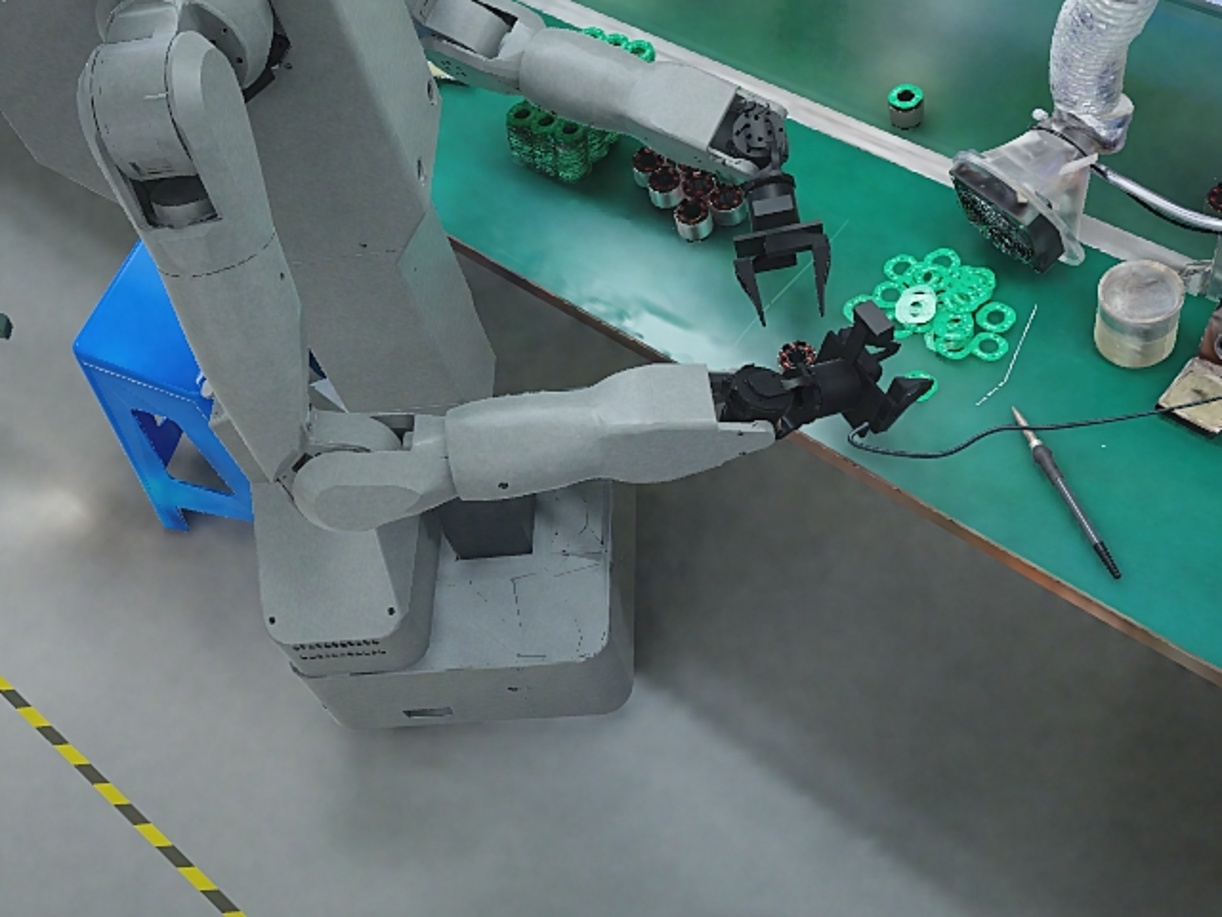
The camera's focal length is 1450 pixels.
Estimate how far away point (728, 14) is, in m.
2.105
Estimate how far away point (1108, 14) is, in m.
1.437
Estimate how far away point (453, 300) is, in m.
1.853
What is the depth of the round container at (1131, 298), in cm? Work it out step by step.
Physical size: about 11.7 cm
Edges: (1135, 366), (1144, 259)
Apparent size = sqrt((1144 - 1135)^2 + (366 - 259)^2) = 107 px
Depth = focal length * physical size / apparent size = 1450 * 11.7 / 107 = 158.6 cm
